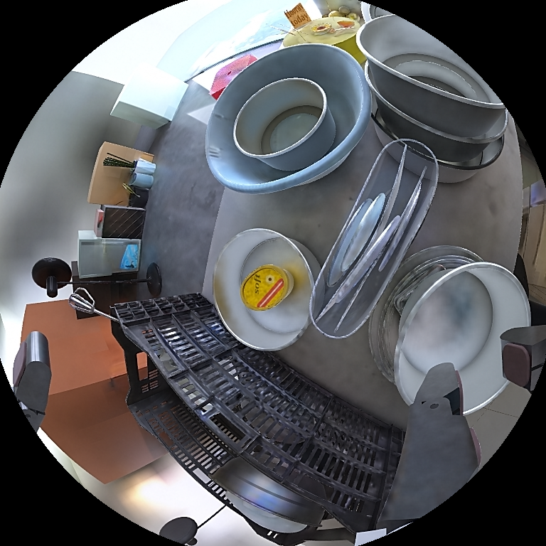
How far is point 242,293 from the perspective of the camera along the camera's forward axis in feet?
1.133

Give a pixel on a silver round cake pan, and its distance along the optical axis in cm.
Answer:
[221, 291], 36.3 cm

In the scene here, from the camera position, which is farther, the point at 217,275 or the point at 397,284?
the point at 217,275

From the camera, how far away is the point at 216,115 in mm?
299

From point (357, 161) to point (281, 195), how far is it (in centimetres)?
15.1

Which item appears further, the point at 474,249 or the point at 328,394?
the point at 328,394

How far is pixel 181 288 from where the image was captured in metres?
1.667

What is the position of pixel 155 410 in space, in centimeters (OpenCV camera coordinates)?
(-36.0, 42.1, 42.4)

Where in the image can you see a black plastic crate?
(185, 316)

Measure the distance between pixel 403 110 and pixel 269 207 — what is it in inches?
11.10

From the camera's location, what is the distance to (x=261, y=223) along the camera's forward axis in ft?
1.220

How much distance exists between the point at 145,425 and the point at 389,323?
653 mm

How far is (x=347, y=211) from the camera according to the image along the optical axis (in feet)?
0.940

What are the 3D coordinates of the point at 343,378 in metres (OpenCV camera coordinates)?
(0.127, 0.189, 0.302)

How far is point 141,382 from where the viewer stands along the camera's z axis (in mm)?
411

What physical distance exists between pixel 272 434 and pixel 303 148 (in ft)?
1.763

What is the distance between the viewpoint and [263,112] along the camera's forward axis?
1.015ft

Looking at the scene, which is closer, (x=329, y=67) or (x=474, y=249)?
(x=474, y=249)

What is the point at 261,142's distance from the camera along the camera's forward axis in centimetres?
35.3
